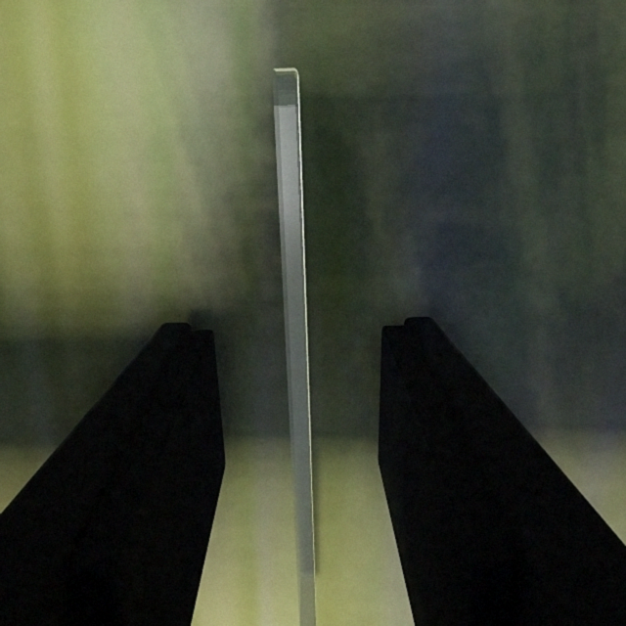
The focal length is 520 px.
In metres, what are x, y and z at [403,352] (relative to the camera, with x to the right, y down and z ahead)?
(0.011, 0.005, 0.062)

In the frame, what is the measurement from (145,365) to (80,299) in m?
0.03

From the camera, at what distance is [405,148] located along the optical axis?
0.245ft

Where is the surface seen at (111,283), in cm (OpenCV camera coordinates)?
(-3.1, -0.5, 8.1)

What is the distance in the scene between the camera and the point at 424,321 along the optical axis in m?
0.07

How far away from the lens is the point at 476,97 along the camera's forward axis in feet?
0.24

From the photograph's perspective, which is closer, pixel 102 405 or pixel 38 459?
pixel 102 405

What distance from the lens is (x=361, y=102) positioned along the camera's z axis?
0.07 metres

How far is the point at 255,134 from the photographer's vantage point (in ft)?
0.24

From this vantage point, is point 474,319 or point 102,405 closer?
point 102,405

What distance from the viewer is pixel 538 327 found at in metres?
0.08

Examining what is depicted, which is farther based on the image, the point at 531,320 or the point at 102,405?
the point at 531,320

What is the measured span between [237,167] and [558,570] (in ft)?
0.20

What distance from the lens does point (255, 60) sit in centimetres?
7.0

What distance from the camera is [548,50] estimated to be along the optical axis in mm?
70

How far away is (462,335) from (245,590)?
0.07 metres

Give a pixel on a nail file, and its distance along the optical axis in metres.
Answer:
(303, 495), 0.079 metres
